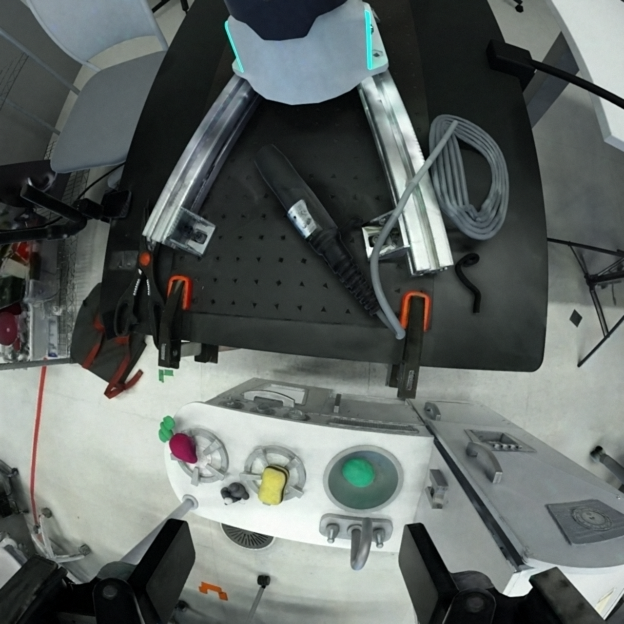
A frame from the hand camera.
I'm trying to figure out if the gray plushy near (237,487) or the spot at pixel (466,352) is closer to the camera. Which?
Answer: the spot at pixel (466,352)
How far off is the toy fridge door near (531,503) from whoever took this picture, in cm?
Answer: 26.4 cm
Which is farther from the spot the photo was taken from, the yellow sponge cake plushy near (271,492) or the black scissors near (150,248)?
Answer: the yellow sponge cake plushy
